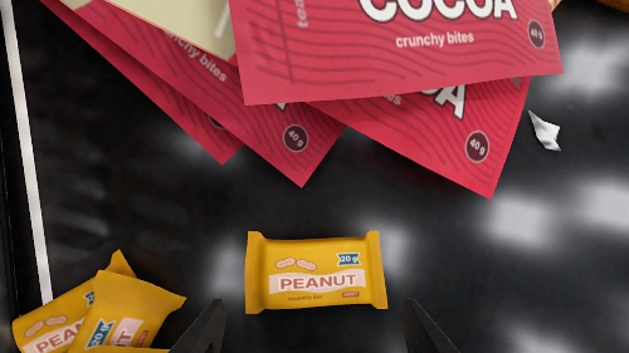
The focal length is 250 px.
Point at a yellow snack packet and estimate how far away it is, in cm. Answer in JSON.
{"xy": [281, 276], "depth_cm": 12.8}
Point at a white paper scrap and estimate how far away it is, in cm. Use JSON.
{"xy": [547, 140], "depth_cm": 14.1}
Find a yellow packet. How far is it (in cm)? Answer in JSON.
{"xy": [125, 307], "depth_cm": 12.6}
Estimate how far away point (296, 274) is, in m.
0.13
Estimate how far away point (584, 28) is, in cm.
14.7
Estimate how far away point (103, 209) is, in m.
0.14
